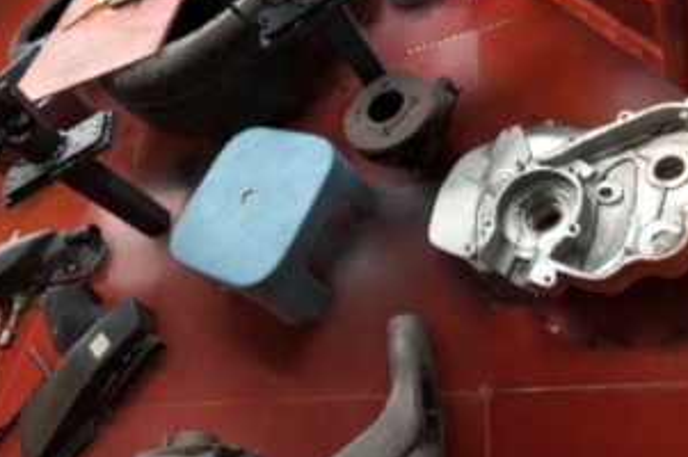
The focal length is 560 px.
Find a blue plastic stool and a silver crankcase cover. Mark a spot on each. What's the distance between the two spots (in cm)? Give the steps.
Blue plastic stool: at (211, 243), depth: about 77.9 cm
Silver crankcase cover: at (602, 186), depth: about 64.2 cm
Difference in the image plane: about 50.0 cm
Depth difference = 77.9 - 64.2 = 13.7 cm
Total distance = sqrt(difference in the image plane^2 + depth difference^2) = sqrt(50.0^2 + 13.7^2) = 51.8 cm
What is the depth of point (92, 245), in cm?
107.8
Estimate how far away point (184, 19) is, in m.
1.46
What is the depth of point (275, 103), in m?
1.05
